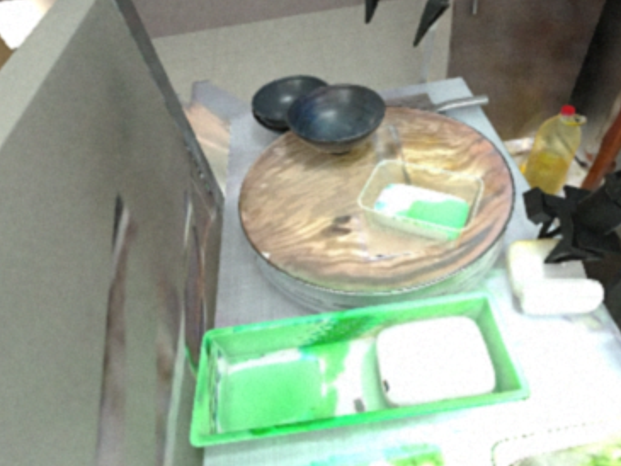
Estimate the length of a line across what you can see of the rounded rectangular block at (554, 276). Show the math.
True size ≈ 11.4 cm
Edges: (509, 276), (586, 276)
Size in the image = 586 − 509 = 77 px
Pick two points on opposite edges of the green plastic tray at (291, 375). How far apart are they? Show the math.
True size ≈ 41.9 cm
Edges: (195, 389), (513, 343)
Size in the image = √((513 − 195)² + (389 − 343)²) = 321 px
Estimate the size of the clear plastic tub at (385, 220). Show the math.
True size ≈ 16.9 cm
Edges: (364, 188), (474, 216)
Size in the image = √((474 − 364)² + (216 − 188)²) = 114 px
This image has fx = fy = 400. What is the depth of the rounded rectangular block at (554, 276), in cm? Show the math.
Distance = focal length × true size / size in the image = 400 × 11.4 / 77 = 59.2 cm
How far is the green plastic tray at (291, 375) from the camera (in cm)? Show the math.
Distance = focal length × true size / size in the image = 400 × 41.9 / 321 = 52.2 cm
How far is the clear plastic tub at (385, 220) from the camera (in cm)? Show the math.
Distance = focal length × true size / size in the image = 400 × 16.9 / 114 = 59.3 cm
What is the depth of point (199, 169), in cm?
77.4
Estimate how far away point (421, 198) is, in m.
0.619
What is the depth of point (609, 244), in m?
0.541
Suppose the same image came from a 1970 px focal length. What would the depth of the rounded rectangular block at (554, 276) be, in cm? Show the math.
Distance = focal length × true size / size in the image = 1970 × 11.4 / 77 = 291.7 cm
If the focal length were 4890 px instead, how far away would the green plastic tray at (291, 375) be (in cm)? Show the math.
Distance = focal length × true size / size in the image = 4890 × 41.9 / 321 = 638.3 cm
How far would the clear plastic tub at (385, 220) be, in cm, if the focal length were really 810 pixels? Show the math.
Distance = focal length × true size / size in the image = 810 × 16.9 / 114 = 120.1 cm
